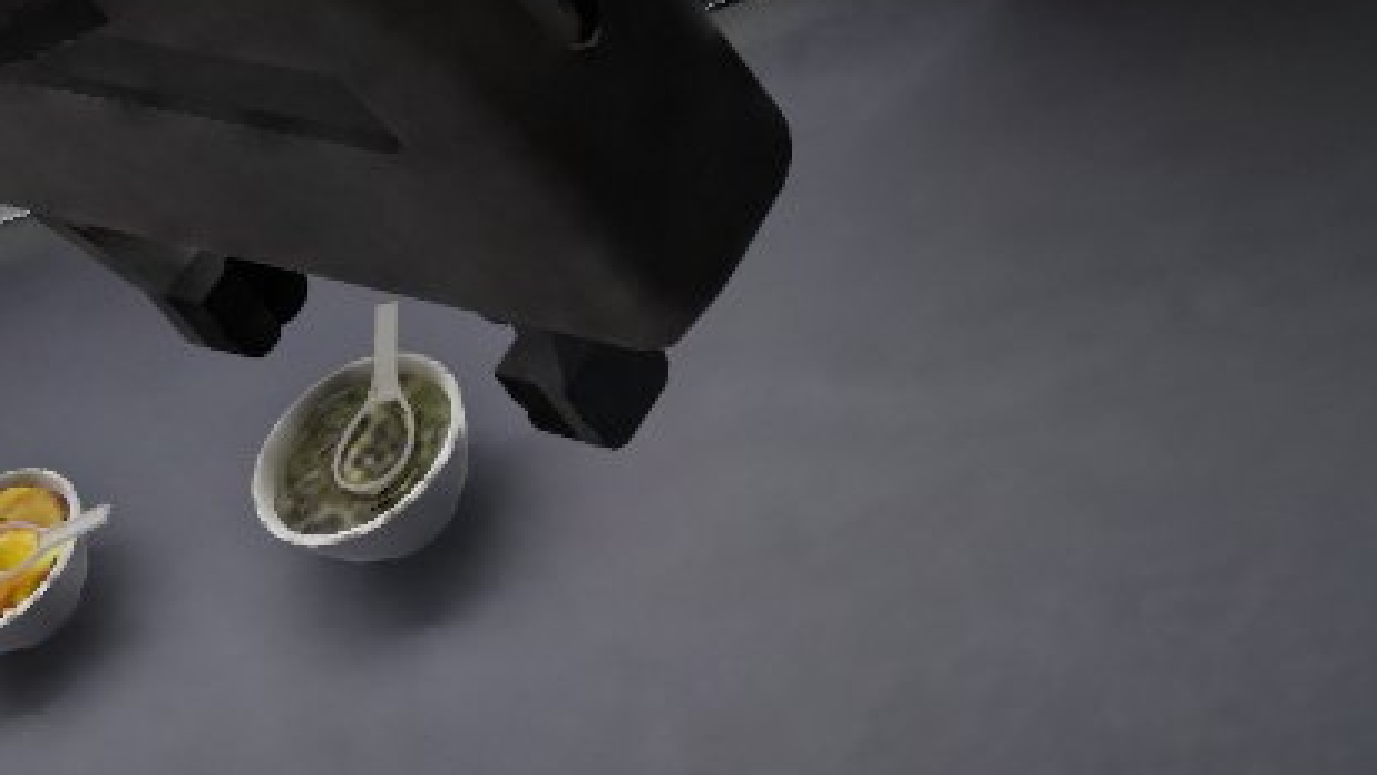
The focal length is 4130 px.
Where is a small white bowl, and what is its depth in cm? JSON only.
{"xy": [389, 415], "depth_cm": 75.5}
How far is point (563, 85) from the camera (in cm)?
52.5
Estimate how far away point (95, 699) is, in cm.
76.6
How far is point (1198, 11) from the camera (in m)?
0.759
